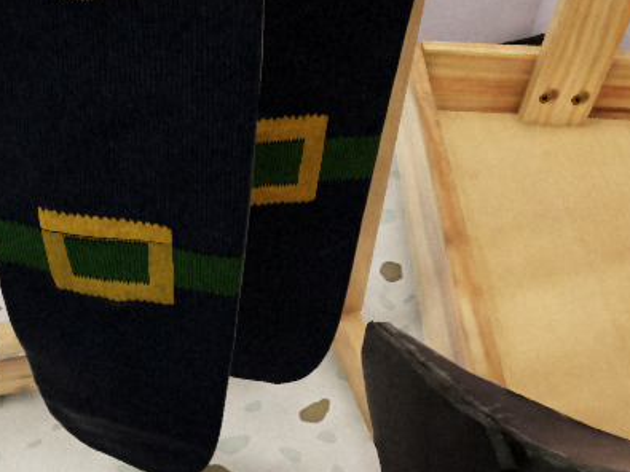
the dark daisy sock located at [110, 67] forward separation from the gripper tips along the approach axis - 3.5cm
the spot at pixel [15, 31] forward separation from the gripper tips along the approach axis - 4.3cm
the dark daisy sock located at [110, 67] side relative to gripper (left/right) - left
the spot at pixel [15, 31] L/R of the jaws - left
